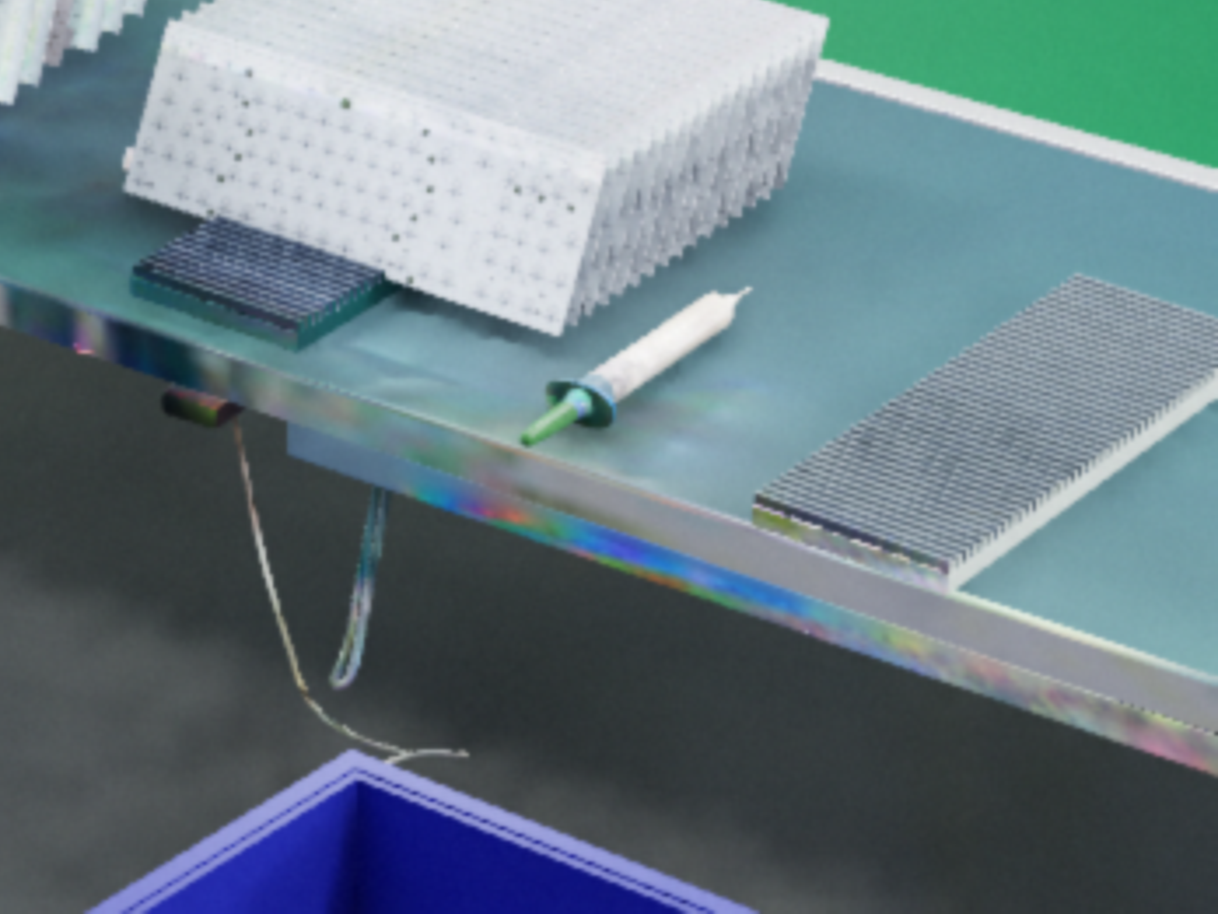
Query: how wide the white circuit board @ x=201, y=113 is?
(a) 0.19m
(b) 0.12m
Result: (b) 0.12m
